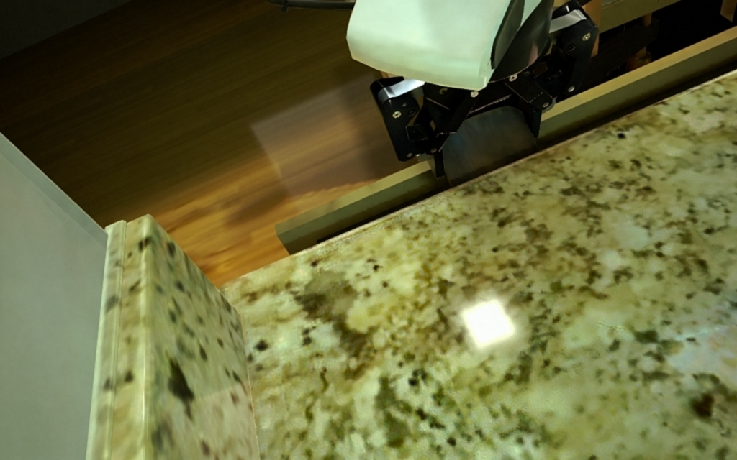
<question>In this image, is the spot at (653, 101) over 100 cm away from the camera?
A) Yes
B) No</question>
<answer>B)</answer>
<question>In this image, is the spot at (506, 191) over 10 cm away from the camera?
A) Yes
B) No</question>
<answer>A)</answer>
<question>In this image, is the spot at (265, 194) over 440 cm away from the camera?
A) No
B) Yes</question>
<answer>A)</answer>
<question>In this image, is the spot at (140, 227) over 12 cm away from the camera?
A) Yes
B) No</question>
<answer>A)</answer>
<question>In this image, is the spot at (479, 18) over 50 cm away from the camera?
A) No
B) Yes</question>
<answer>A)</answer>
